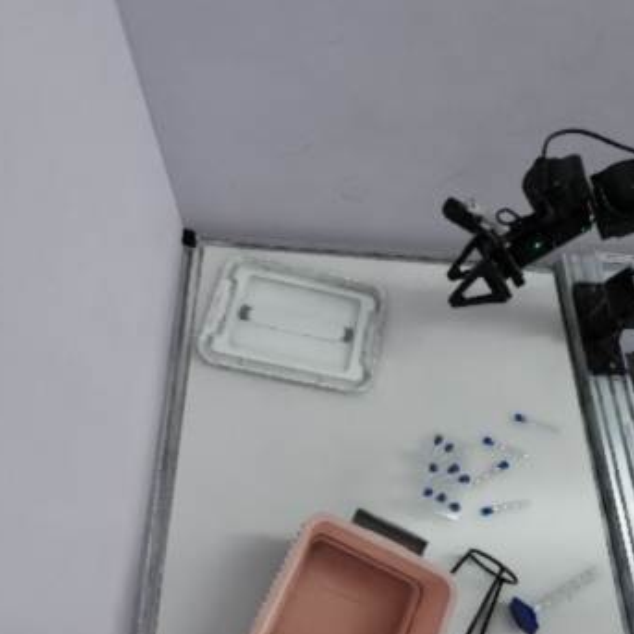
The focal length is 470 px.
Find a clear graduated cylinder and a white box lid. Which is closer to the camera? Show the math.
Clear graduated cylinder: pixel (559, 594), depth ≈ 72.4 cm
White box lid: pixel (276, 322), depth ≈ 83.9 cm
Depths: 72.4 < 83.9
Closer: clear graduated cylinder
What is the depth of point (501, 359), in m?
0.895
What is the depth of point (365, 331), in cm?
86.5
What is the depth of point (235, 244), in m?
0.923
